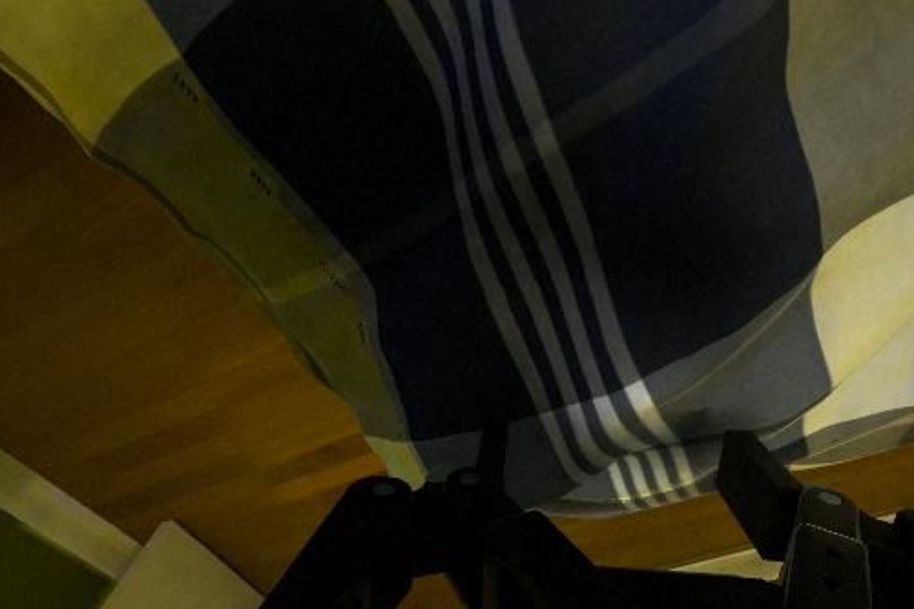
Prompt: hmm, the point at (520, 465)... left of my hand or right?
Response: Left

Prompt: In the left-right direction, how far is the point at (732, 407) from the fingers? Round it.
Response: 5 centimetres right

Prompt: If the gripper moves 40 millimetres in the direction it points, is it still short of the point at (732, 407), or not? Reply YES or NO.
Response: NO

